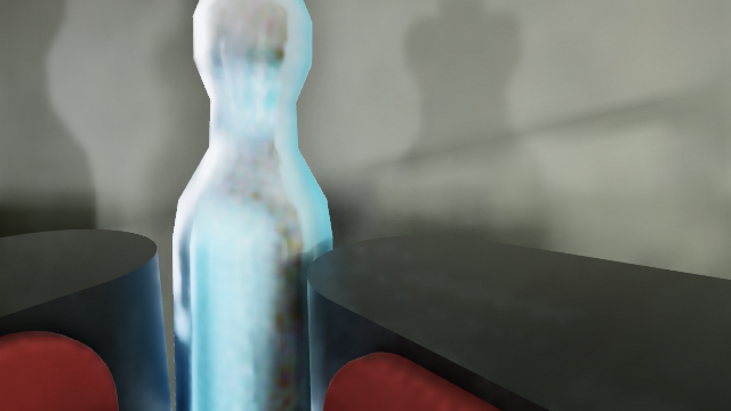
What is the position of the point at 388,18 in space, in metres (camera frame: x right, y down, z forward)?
(0.004, -0.031, 0.098)

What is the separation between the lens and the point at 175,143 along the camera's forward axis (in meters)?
0.107

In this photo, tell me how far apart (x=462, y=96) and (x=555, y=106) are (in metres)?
0.015

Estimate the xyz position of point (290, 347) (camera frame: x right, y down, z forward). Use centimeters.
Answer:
(-0.8, 1.6, 6.8)

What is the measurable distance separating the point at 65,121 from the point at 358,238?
0.057 metres

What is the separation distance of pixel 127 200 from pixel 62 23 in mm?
33

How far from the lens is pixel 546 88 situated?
96 millimetres

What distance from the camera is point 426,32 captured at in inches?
3.85

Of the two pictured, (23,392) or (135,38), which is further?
(135,38)

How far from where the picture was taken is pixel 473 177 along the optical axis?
0.100 metres

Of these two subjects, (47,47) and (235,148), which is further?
(47,47)

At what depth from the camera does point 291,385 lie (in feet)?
0.224

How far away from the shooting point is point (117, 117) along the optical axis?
10.7 centimetres

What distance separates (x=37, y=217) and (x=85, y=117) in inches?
0.86

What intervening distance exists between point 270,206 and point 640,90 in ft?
0.208

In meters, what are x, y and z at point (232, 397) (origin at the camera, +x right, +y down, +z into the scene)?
(-0.015, 0.021, 0.067)

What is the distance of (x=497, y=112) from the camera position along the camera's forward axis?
9.8 cm

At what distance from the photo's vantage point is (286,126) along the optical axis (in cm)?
7.1

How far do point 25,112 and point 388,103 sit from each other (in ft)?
0.219

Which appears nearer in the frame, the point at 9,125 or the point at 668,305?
the point at 668,305

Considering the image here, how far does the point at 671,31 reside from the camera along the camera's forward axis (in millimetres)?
93
